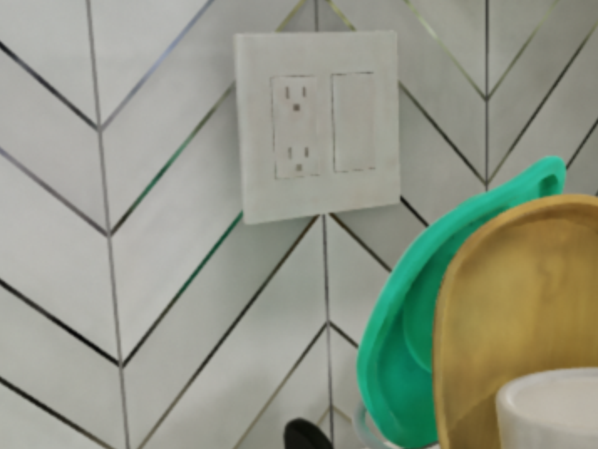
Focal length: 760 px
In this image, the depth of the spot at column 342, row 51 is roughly 52 centimetres.
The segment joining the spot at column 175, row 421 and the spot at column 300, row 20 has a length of 28 centimetres.
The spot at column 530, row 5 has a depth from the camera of 60 centimetres.
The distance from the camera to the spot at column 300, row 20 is 50 centimetres.
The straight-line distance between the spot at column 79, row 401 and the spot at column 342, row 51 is 28 centimetres.
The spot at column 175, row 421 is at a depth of 50 centimetres.
